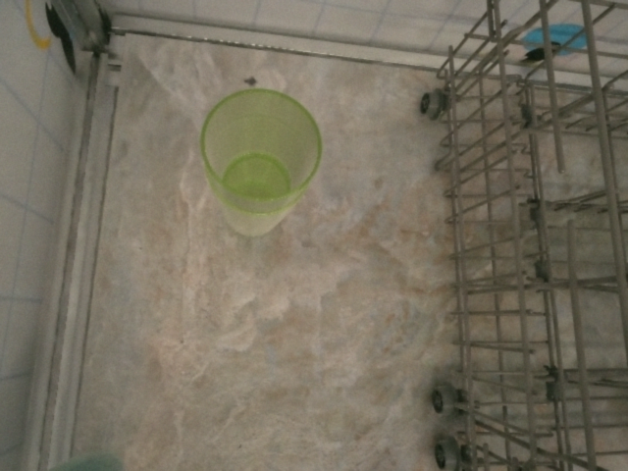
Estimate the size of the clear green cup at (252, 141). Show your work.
Real size ≈ 8.4 cm
Opposite edges: (216, 105), (302, 190)
Size in the image = √((302 - 216)² + (190 - 105)²) = 121 px
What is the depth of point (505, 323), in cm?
49.8
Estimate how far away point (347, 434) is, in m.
0.443
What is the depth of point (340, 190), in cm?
49.3
